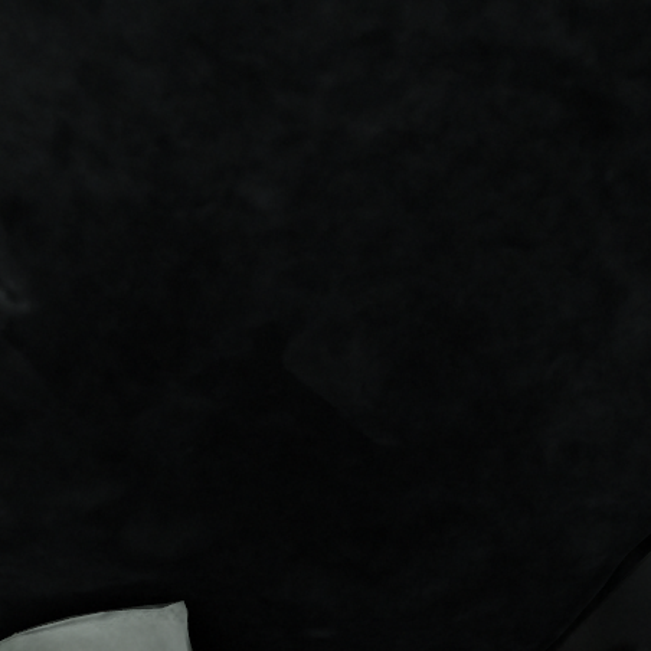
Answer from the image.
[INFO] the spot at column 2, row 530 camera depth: 18.5 cm
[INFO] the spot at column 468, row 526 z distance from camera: 17.5 cm
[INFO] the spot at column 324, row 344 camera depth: 16.4 cm
